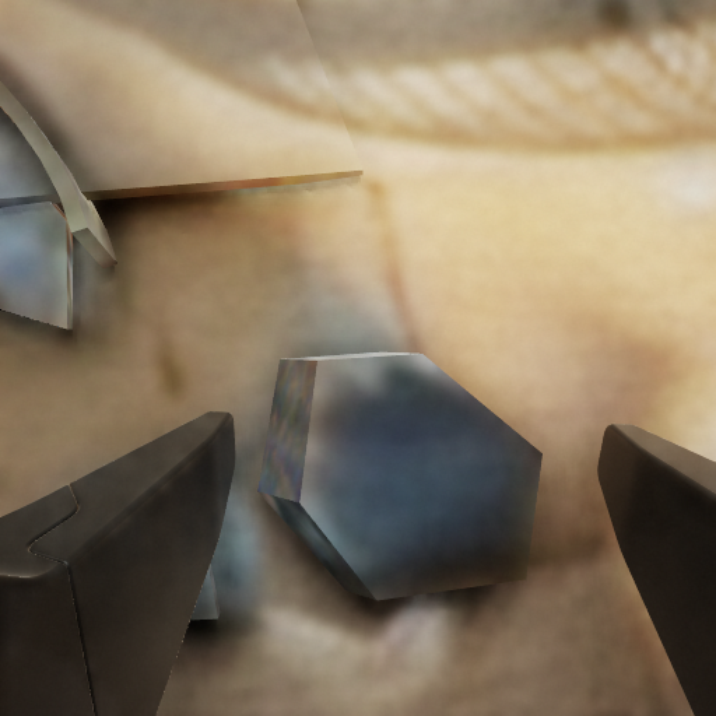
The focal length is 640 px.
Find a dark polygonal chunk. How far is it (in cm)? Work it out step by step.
Position in the image: (456, 516)
Edge pixels: (263, 458), (536, 495)
Size in pixels = √((536 − 263)² + (495 − 458)²) = 275 px
Physical size ≈ 4.9 cm
Depth = focal length × physical size ÷ size in pixels = 640 × 4.9 ÷ 275 = 11.4 cm
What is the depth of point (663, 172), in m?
0.140
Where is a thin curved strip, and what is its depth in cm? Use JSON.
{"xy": [97, 242], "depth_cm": 12.1}
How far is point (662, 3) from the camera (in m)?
0.150
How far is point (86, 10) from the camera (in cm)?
13.6
